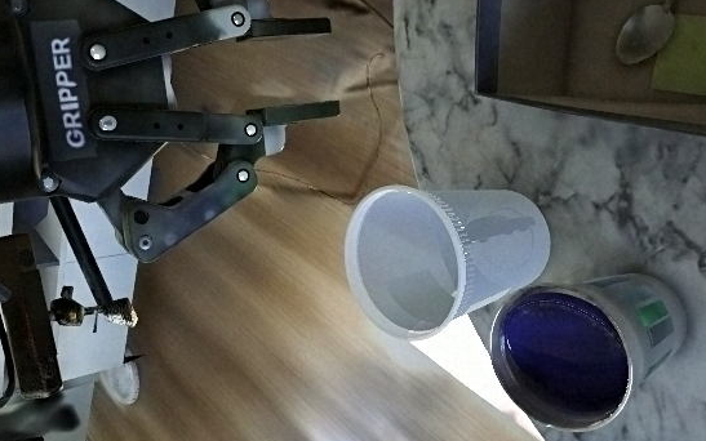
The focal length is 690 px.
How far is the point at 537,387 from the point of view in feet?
1.57

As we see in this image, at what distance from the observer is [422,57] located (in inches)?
25.42

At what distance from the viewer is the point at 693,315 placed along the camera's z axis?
0.50 m

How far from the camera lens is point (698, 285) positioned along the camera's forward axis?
0.49m

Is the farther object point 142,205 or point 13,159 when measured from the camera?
point 142,205

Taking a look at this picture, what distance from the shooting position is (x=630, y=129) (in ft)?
1.69

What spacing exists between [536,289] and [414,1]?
1.044ft

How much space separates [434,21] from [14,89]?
0.48m

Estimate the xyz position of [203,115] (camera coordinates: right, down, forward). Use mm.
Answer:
(-58, -41, 265)

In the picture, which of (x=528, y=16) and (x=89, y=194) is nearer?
(x=89, y=194)

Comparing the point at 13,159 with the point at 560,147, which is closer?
the point at 13,159

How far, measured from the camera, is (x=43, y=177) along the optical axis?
244mm

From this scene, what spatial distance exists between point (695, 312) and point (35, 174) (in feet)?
1.46

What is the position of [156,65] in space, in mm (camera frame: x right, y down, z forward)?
(-75, -59, 258)

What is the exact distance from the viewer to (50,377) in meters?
0.72

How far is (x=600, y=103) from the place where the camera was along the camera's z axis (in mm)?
487

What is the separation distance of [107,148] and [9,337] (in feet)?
1.84
